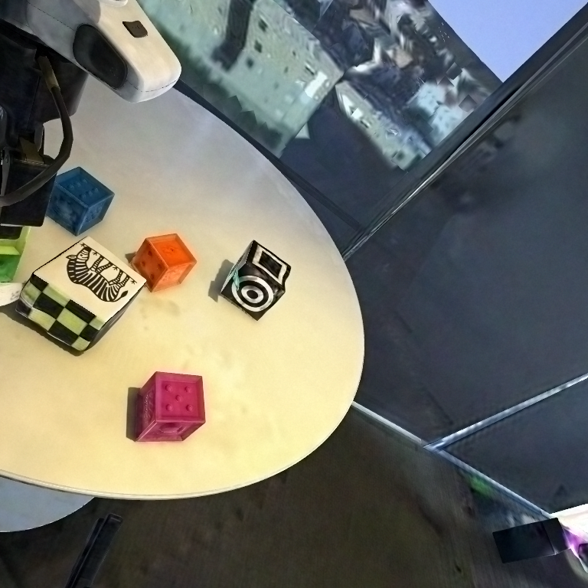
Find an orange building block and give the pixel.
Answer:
(173,254)

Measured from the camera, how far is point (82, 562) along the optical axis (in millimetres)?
397

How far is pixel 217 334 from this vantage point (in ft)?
1.784

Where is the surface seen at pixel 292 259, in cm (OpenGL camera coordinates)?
(-0.2, 7.5, -80.4)

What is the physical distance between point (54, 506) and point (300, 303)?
1.075 m

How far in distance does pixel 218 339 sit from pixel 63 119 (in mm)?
366

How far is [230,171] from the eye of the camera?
0.857 metres

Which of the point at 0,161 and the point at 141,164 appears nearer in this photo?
the point at 0,161

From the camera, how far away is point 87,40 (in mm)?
215

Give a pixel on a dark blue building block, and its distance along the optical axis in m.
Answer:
[75,210], 0.470 m

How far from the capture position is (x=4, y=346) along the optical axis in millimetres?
363

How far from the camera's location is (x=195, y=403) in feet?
1.311

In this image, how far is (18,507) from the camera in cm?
109.8

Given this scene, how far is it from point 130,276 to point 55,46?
0.752ft

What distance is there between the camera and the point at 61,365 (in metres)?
0.386

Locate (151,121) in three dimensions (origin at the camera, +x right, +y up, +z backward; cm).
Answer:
(-29.4, 35.8, -77.0)

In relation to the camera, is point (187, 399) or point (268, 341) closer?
point (187, 399)

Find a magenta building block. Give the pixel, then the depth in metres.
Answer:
(171, 413), 0.377 metres

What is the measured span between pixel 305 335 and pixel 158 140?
487 millimetres

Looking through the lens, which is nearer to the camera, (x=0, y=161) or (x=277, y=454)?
(x=0, y=161)
